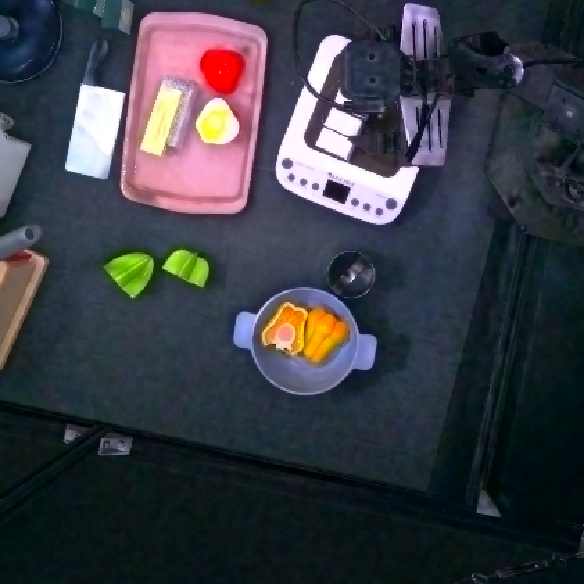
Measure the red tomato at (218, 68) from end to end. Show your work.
Real span ≈ 5.1 cm
Endpoints: (199, 60), (241, 78)
Span in the image = √((241 - 199)² + (78 - 60)²) = 46 px
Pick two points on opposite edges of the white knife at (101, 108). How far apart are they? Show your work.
Real span ≈ 5.2 cm
Endpoints: (77, 104), (121, 112)
Span in the image = √((121 - 77)² + (112 - 104)²) = 45 px
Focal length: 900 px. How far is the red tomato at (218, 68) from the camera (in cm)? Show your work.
Distance from the camera = focal length · real span / span in the image = 900 · 5.1 / 46 = 99.8 cm
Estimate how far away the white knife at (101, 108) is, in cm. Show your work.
Distance from the camera = focal length · real span / span in the image = 900 · 5.2 / 45 = 104.0 cm
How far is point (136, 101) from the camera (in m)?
1.032
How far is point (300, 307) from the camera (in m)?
1.019
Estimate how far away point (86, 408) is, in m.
1.053
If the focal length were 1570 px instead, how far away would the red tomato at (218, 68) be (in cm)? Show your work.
Distance from the camera = focal length · real span / span in the image = 1570 · 5.1 / 46 = 174.1 cm
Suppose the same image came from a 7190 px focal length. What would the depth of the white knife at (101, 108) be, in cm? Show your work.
Distance from the camera = focal length · real span / span in the image = 7190 · 5.2 / 45 = 830.8 cm
